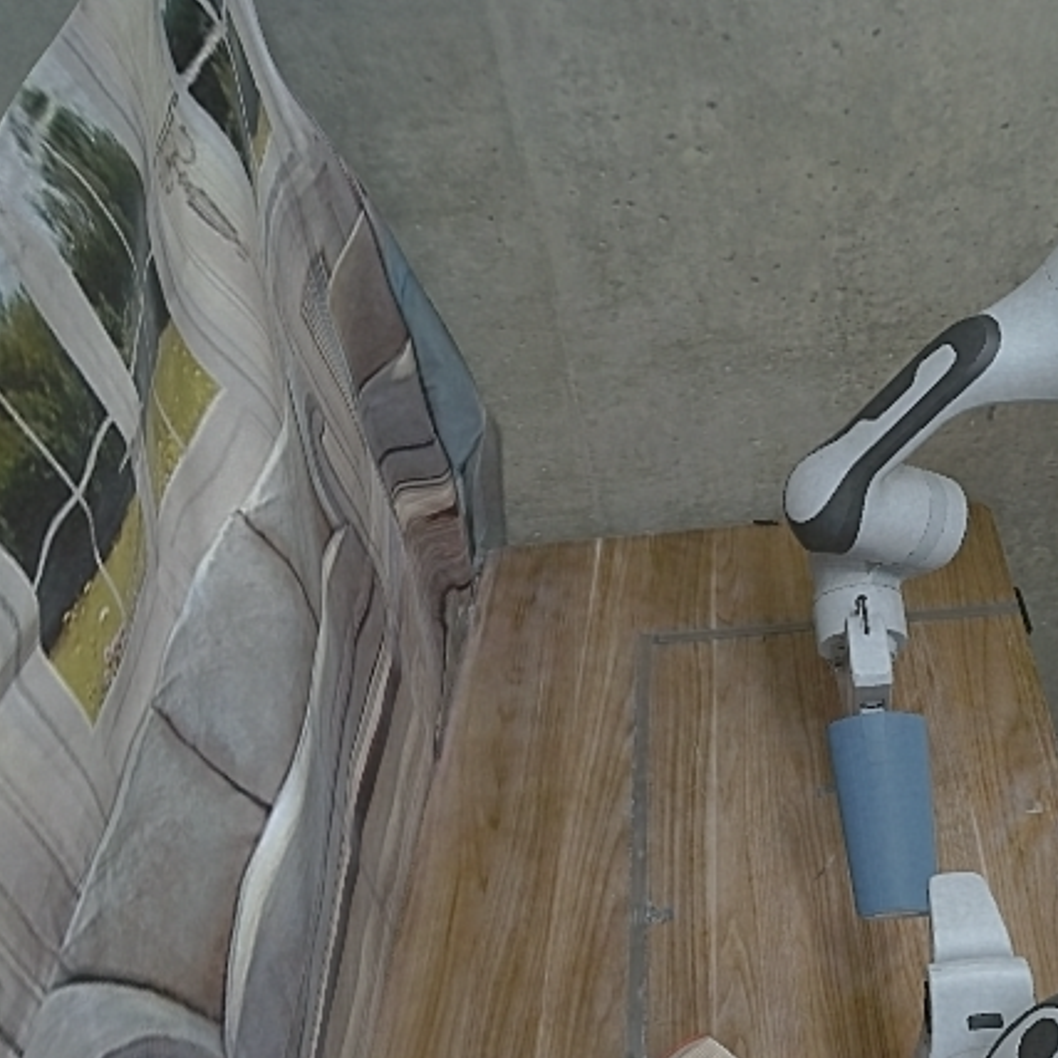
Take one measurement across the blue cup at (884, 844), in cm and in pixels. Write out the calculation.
Real span ≈ 17.7 cm
Opposite edges: (874, 711), (891, 919)
Apparent span = √((891 - 874)² + (919 - 711)²) = 209 px
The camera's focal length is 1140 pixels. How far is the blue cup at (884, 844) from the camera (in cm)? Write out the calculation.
Distance from the camera = focal length · real span / apparent span = 1140 · 17.7 / 209 = 96.5 cm
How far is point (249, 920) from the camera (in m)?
0.863
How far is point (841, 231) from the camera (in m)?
1.367
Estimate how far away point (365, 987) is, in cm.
113.9
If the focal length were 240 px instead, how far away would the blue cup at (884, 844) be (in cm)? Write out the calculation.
Distance from the camera = focal length · real span / apparent span = 240 · 17.7 / 209 = 20.3 cm
